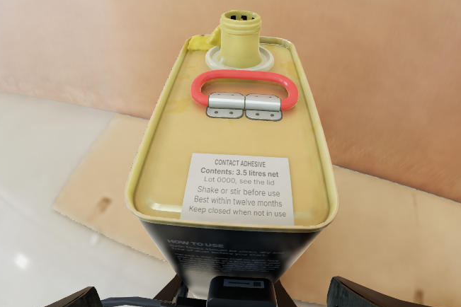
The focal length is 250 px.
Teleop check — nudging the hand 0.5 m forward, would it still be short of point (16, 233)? no
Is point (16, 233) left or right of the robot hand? left
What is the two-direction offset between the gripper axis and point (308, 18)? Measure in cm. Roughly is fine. right: 12 cm, up: 18 cm
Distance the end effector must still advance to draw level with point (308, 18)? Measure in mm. 212 mm
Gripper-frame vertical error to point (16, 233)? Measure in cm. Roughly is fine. down: 13 cm
